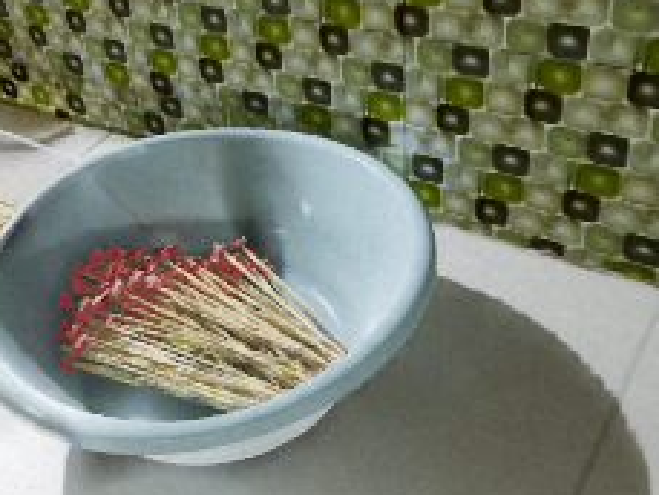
### Looking at this photo, what's the depth of the surface at column 473, row 130?
about 72.1 cm

### Between the surface at column 139, row 217 and the surface at column 574, row 404, which is further from where the shot was taken?
the surface at column 139, row 217

### What's the depth to the surface at column 542, row 427?
about 61.3 cm

### the depth at the red-tipped sticks at column 171, row 303?
about 68.0 cm

### What distance is there between the surface at column 542, row 427 and the red-tipped sticks at column 171, row 303?
about 28.9 cm

### Between the surface at column 202, row 4 and the surface at column 453, row 352, which is nearer the lens?
the surface at column 453, row 352

### From where this photo was taken, how far away is the surface at column 286, row 191?
about 73.2 cm

### For the log: distance between the surface at column 139, row 217 and the surface at column 202, row 4?
about 21.7 cm

